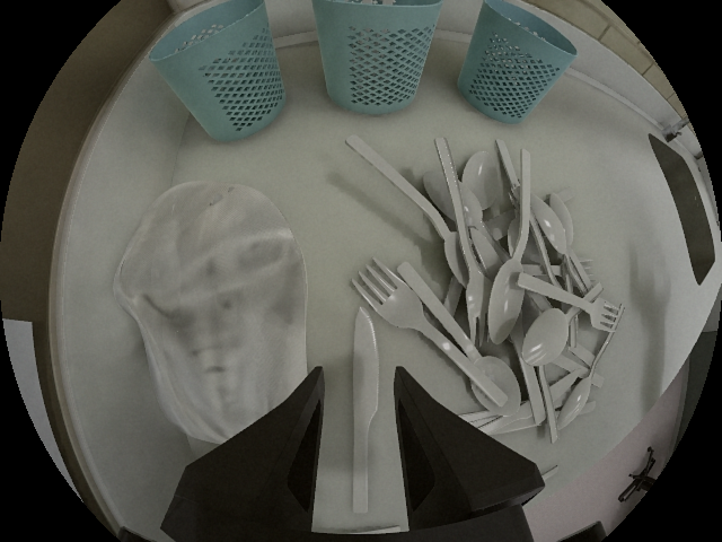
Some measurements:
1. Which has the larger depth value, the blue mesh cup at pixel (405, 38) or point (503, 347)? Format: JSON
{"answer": "point (503, 347)"}
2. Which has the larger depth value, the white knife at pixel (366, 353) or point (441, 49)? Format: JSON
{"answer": "point (441, 49)"}
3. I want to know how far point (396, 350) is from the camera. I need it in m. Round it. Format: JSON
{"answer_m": 0.15}
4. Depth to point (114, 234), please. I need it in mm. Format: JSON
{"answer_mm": 107}
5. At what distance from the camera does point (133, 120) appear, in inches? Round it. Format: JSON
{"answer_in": 4}
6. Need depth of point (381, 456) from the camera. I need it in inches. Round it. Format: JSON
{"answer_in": 5}
